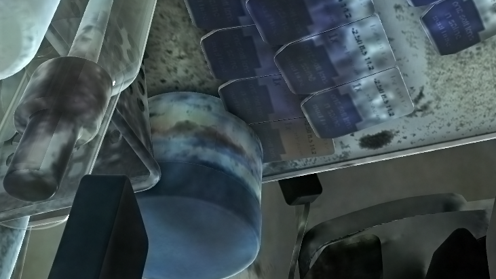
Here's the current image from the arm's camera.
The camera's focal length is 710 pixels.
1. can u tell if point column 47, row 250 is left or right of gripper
left
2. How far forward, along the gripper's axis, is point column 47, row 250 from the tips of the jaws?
roughly 7.7 inches
